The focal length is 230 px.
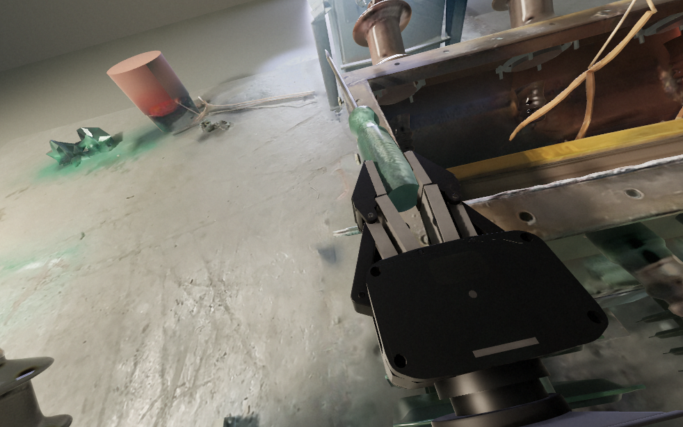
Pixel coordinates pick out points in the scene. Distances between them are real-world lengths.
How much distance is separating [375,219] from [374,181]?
3.1 cm

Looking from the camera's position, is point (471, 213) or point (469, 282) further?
point (471, 213)

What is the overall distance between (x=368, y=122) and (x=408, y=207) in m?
0.095

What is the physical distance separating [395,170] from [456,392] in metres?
0.122

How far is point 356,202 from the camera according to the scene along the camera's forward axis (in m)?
0.150

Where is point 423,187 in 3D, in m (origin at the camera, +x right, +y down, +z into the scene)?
(0.055, -0.017, 0.150)

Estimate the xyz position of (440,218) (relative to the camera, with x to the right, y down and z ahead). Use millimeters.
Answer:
(58, 2, 131)

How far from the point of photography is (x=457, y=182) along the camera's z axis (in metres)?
0.147

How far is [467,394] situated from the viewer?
0.277 ft

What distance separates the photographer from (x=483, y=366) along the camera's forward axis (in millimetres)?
76

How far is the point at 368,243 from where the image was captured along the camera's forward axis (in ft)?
0.441

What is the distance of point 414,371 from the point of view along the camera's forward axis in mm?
78

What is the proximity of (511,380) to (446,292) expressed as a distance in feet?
0.105

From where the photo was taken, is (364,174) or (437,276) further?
(364,174)

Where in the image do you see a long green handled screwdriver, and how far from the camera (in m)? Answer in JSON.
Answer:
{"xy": [369, 139], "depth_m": 0.193}

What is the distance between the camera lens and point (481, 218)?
0.132 meters

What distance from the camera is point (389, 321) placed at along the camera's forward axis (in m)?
0.089

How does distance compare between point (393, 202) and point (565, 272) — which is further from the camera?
point (393, 202)
